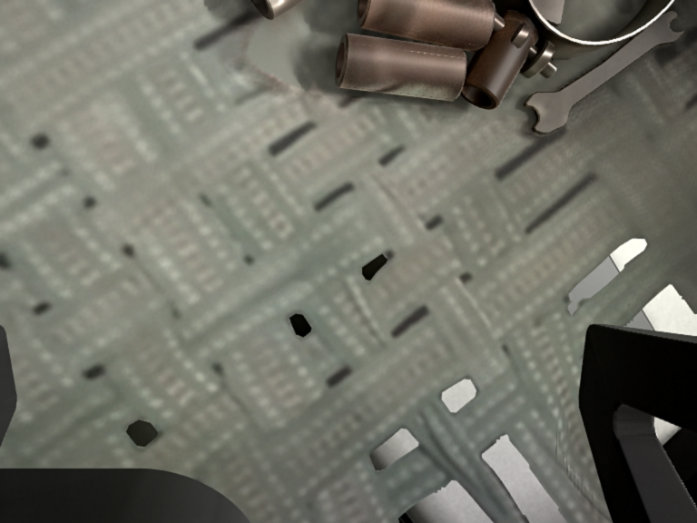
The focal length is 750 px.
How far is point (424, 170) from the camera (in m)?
0.408
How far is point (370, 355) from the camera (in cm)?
39.6
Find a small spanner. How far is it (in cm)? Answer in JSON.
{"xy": [557, 112], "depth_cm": 42.3}
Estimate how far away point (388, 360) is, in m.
0.399
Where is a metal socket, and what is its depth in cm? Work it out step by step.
Pixel: (396, 64)
Edge pixels: (336, 59), (465, 75)
Size in the image = √((465 - 336)² + (75 - 59)²) = 130 px
Actual size ≈ 6.7 cm
Distance from the camera = focal length · actual size / size in the image = 750 · 6.7 / 130 = 38.7 cm
